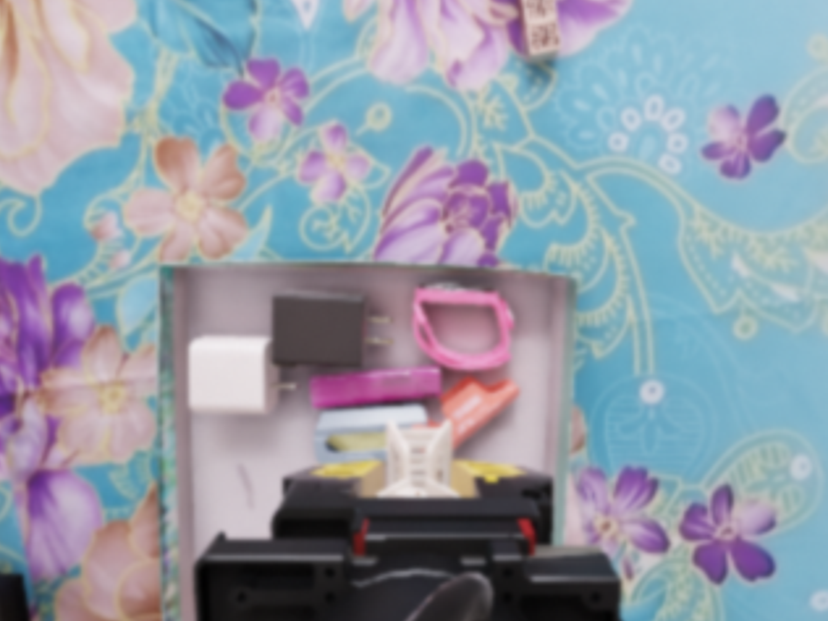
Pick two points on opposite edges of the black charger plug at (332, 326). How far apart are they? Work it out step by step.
Physical size: about 4.1 cm
Edges: (332, 294), (332, 366)
Size in pixels = 366 - 294 = 72 px
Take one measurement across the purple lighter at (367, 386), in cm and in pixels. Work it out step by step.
Physical size: about 8.0 cm
Edges: (309, 392), (439, 380)
Size in pixels = sqrt((439 - 309)^2 + (392 - 380)^2) = 131 px
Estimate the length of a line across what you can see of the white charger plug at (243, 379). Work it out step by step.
Physical size: about 4.3 cm
Edges: (243, 338), (243, 414)
Size in pixels = 414 - 338 = 76 px
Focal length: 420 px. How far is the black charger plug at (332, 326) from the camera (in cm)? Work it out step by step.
Depth = focal length * physical size / size in pixels = 420 * 4.1 / 72 = 23.9 cm
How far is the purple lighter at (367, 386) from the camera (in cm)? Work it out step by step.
Depth = focal length * physical size / size in pixels = 420 * 8.0 / 131 = 25.6 cm
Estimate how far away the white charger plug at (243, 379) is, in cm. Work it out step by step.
Depth = focal length * physical size / size in pixels = 420 * 4.3 / 76 = 23.8 cm
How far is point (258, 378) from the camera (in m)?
0.236
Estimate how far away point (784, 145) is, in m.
0.245
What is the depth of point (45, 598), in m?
0.279
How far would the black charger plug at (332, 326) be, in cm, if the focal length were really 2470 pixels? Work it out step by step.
Depth = focal length * physical size / size in pixels = 2470 * 4.1 / 72 = 140.7 cm
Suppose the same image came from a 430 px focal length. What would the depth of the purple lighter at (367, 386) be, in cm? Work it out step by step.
Depth = focal length * physical size / size in pixels = 430 * 8.0 / 131 = 26.3 cm
